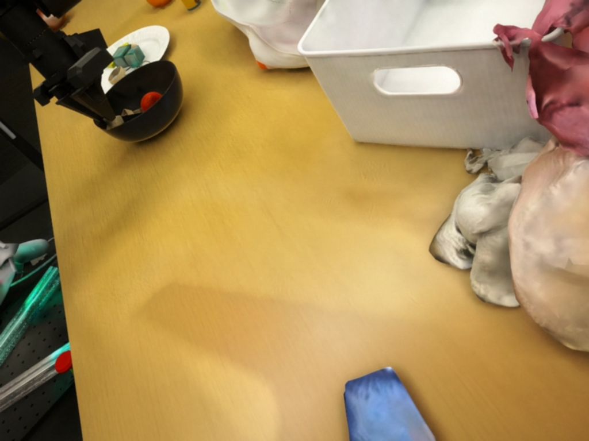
hey which is further back, the surface at (0, 371) or the small green block at (135, 60)
Use a full sentence. -> Of the surface at (0, 371) and the small green block at (135, 60), the one farther from the camera is the small green block at (135, 60).
hey which is further back, the surface at (107, 328) or the surface at (553, 231)
Use a full sentence. -> Of the surface at (107, 328) and the surface at (553, 231), the one farther from the camera is the surface at (107, 328).
hey which is further back, the surface at (121, 333) or the surface at (491, 122)
Use a full sentence. -> Of the surface at (121, 333) and the surface at (491, 122), the one farther from the camera is the surface at (121, 333).
hey which is further back, the surface at (364, 407) or the surface at (26, 341)
Use a full sentence. -> Of the surface at (364, 407) and the surface at (26, 341), the one farther from the camera is the surface at (26, 341).
How far apart are the surface at (121, 333) and the surface at (553, 231) in real space, point to point? Roughly is fine. Use a full sentence. -> The estimated distance from the surface at (553, 231) to the surface at (121, 333) is 52 cm.
How far do you reckon the surface at (0, 371) is from the small green block at (135, 60)? Roughly is fine. Use a full sentence. -> Between the surface at (0, 371) and the small green block at (135, 60), the distance is 66 cm.
How much distance lies between the surface at (364, 407) and the surface at (26, 341), point to point? Roughly is fine. Use a full sentence. -> A string stretched from the surface at (364, 407) to the surface at (26, 341) would measure 77 cm.
